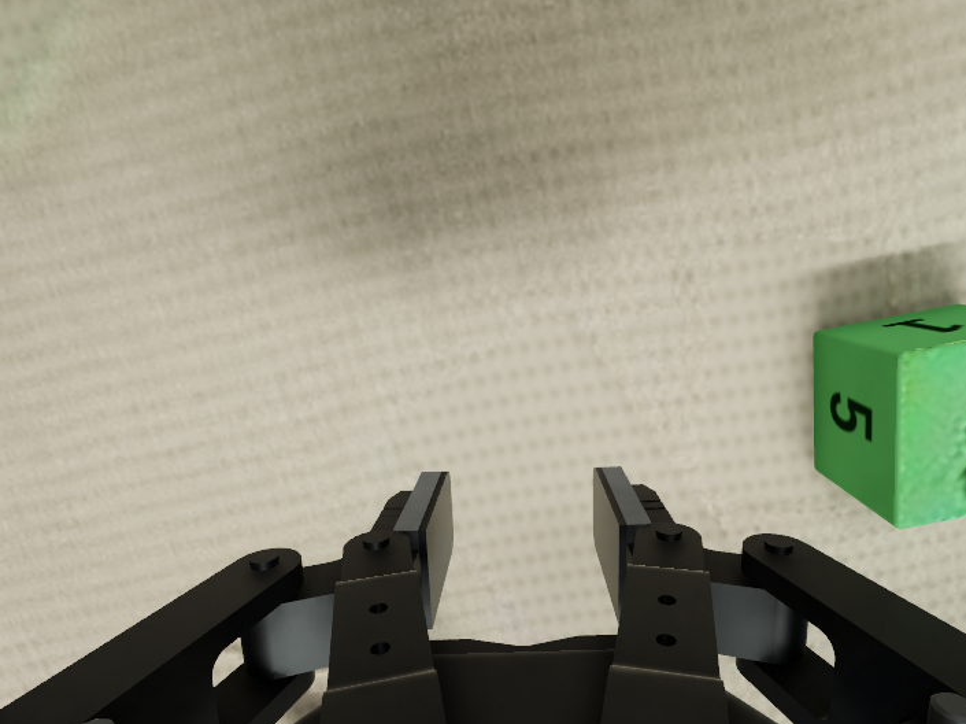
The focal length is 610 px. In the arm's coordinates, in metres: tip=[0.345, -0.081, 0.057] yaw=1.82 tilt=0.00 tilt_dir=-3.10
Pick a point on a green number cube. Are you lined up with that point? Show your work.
Green number cube: at (906, 402)
Going straight down, the gripper lands at: (520, 397)
Offset right in the image ≈ 0.136 m
Offset up in the image ≈ 0.010 m
Image right, in the arm's axes = (cos(yaw), sin(yaw)) = (cos(1.82), sin(1.82)) = (-0.247, 0.969)
Image up, in the arm's axes = (-sin(yaw), cos(yaw)) = (-0.969, -0.247)
Move = offset right × image right + offset up × image up = 0.136 × (-0.247, 0.969) + 0.010 × (-0.969, -0.247) = (-0.043, 0.129) m
New position = tip + move = (0.345, -0.081) + (-0.043, 0.129) = (0.302, 0.048) m
Distance to move = √((-0.043)² + 0.129²) = 0.136 m
Lined up (within 0.02 m)? 0.136 ≥ 0.02, so no
